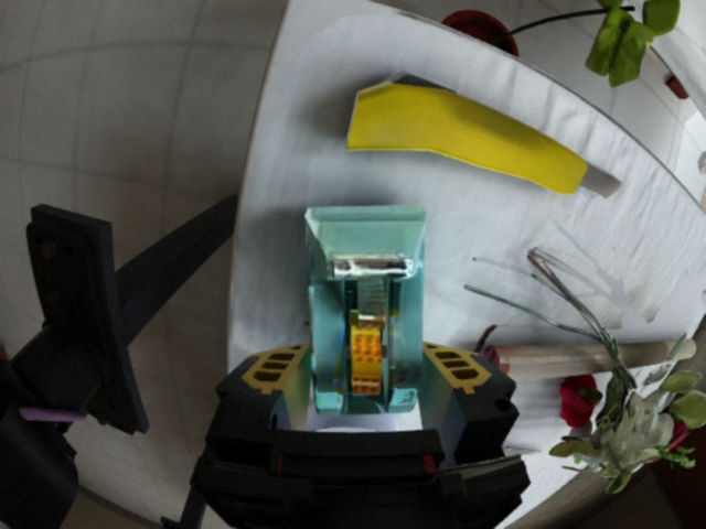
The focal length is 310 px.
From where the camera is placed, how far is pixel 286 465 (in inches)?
2.71

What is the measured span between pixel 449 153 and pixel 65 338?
0.837 ft

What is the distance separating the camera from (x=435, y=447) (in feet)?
0.237

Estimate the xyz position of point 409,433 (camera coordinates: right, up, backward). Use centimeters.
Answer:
(1.6, -4.8, -7.7)

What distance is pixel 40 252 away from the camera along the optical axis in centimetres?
12.9

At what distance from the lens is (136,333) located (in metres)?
0.226

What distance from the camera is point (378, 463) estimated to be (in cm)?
7.0

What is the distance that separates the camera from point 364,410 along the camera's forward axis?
14.7cm

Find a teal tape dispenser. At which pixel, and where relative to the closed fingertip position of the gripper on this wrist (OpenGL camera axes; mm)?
(376, 331), offset (4, 20, 39)

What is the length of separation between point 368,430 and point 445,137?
174 mm

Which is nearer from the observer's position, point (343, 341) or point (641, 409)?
point (343, 341)

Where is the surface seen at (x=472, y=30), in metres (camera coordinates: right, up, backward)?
(0.177, 0.346, -0.336)

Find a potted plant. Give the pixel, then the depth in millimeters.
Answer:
[605, 57], 127 millimeters

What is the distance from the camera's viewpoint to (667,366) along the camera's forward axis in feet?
0.469

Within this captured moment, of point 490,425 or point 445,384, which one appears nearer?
point 490,425

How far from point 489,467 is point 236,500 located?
0.073 metres

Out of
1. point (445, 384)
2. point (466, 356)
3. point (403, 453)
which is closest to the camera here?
point (403, 453)

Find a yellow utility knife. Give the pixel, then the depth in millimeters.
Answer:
(396, 115), 111 millimeters

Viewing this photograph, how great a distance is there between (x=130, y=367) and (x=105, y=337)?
0.147 feet

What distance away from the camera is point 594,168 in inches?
4.95
